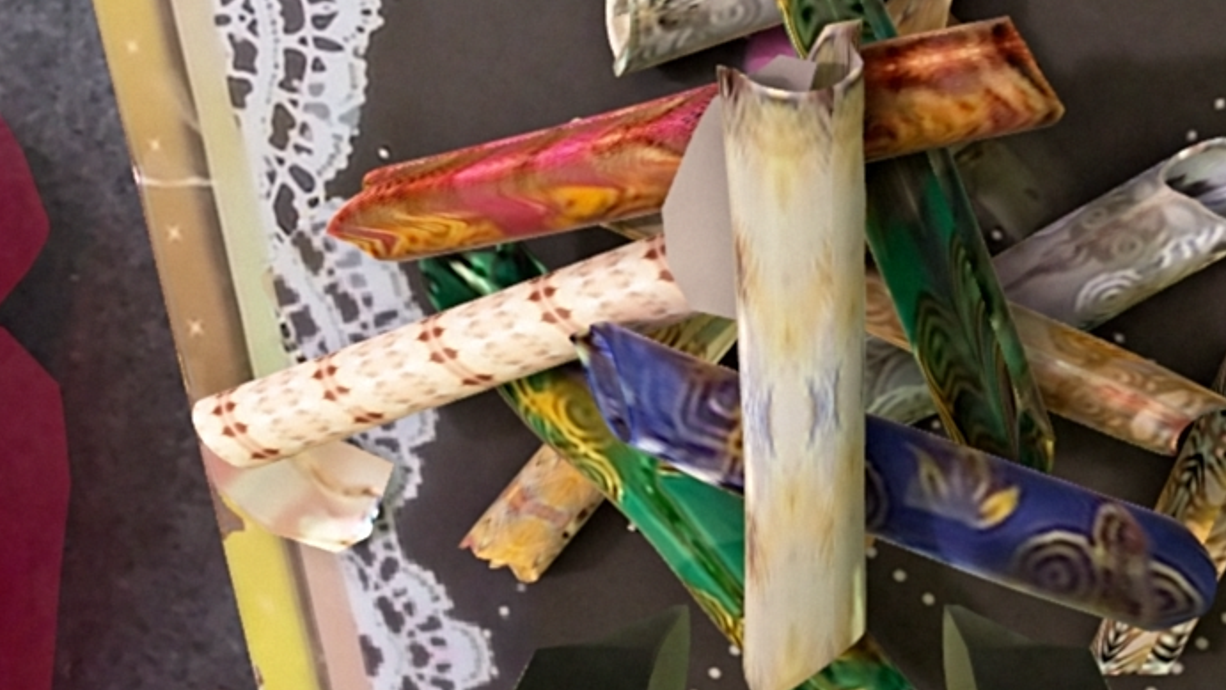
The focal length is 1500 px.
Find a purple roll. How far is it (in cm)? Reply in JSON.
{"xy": [1035, 527], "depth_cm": 22.1}
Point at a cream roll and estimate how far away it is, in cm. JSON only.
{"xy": [779, 242], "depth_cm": 20.8}
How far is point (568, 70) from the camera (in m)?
0.297
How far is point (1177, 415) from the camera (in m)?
0.254
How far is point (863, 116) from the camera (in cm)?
22.3
